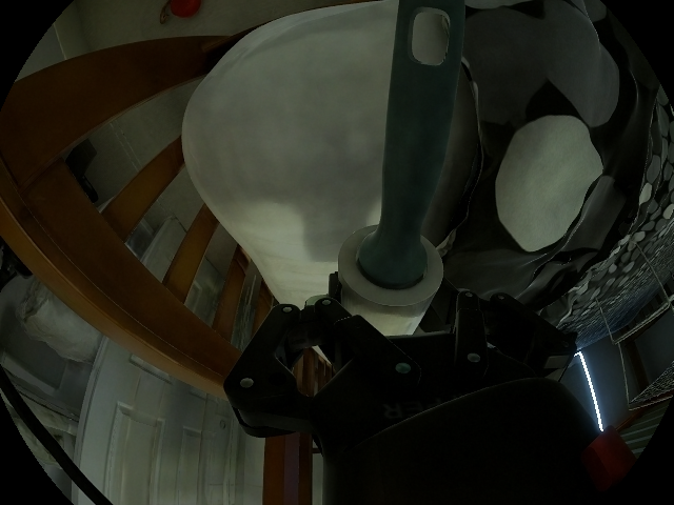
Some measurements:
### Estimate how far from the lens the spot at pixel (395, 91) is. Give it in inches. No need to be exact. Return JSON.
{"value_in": 3}

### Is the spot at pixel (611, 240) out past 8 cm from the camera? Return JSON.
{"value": true}

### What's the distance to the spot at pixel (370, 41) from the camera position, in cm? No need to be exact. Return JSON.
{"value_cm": 16}

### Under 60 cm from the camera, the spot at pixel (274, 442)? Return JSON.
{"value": true}

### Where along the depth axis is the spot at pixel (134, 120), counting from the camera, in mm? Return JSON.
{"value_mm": 767}

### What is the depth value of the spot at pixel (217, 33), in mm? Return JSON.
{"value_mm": 582}

